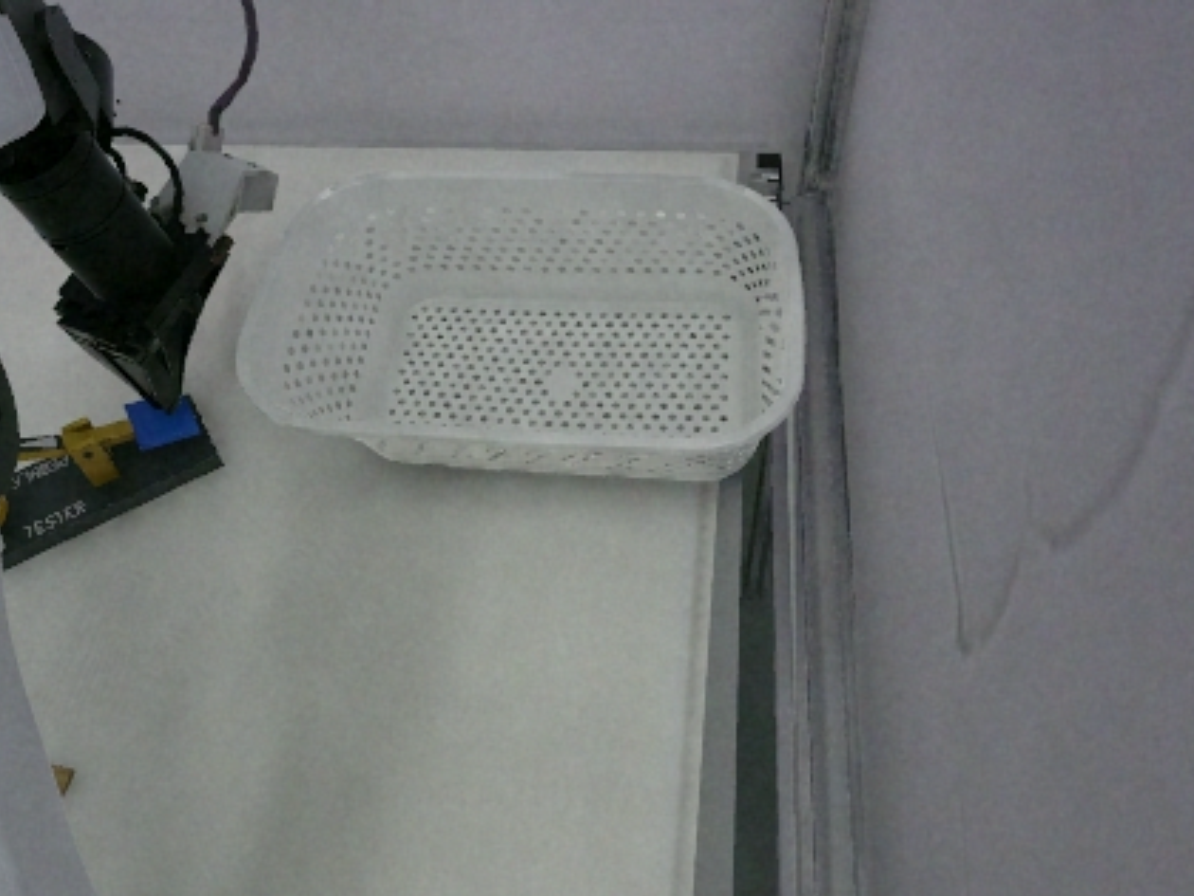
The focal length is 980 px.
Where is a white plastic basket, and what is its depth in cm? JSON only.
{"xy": [439, 283], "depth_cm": 75.7}
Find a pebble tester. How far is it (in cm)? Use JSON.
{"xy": [75, 467], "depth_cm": 68.6}
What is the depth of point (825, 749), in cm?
57.7
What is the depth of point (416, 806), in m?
0.53
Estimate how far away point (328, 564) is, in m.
0.63
